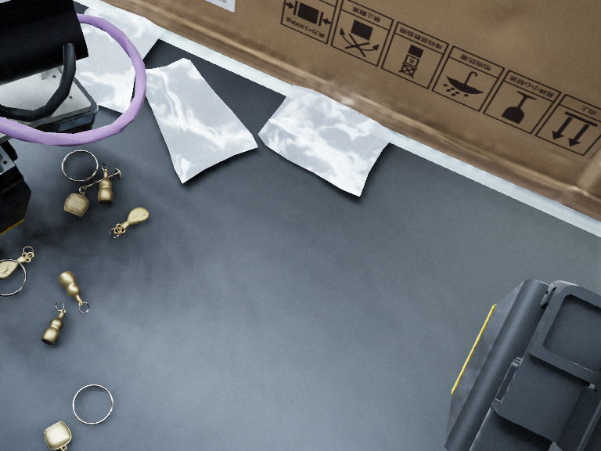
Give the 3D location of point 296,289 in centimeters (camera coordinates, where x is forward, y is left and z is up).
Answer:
(62.4, 0.3, -4.9)

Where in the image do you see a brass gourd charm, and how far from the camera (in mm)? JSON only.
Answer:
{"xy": [105, 184], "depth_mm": 628}

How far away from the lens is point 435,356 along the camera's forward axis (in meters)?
0.615

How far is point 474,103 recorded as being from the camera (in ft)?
2.015

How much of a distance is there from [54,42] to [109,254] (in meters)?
0.212

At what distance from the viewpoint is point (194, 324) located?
1.981 feet

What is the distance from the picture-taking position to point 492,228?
0.663 m

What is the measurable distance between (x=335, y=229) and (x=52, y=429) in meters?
0.256

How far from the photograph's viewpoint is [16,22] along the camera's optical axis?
429 mm

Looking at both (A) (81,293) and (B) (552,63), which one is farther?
(A) (81,293)

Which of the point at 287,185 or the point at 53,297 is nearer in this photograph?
the point at 53,297

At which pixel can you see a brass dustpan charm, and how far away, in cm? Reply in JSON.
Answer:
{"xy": [80, 207], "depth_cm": 62.4}

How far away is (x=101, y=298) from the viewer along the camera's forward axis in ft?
1.980

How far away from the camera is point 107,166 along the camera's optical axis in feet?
2.121

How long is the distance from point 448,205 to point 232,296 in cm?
19.3

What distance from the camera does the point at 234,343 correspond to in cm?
60.2

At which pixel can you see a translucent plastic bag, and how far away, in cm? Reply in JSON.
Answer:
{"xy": [195, 108], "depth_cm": 64.8}

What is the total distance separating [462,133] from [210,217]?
21.1 cm

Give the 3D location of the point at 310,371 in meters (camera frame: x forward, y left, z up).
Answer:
(0.600, -0.007, -0.107)
